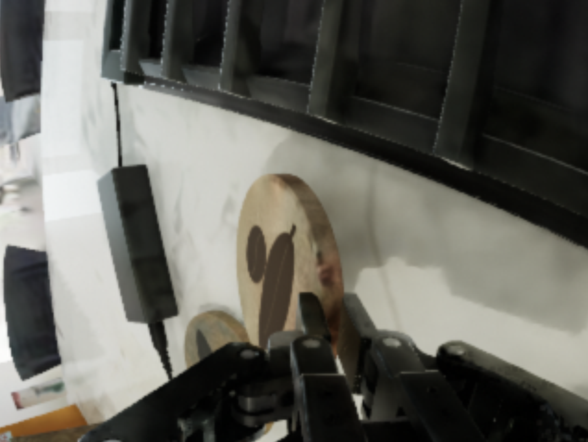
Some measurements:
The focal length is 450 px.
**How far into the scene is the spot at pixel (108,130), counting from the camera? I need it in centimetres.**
40.4 centimetres

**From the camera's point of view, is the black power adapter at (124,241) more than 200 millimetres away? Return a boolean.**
True

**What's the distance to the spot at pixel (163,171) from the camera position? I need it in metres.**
0.333 metres

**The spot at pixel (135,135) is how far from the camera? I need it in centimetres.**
36.1 centimetres

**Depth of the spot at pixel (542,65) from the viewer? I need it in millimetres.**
154 millimetres

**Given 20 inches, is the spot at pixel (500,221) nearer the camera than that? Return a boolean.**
True

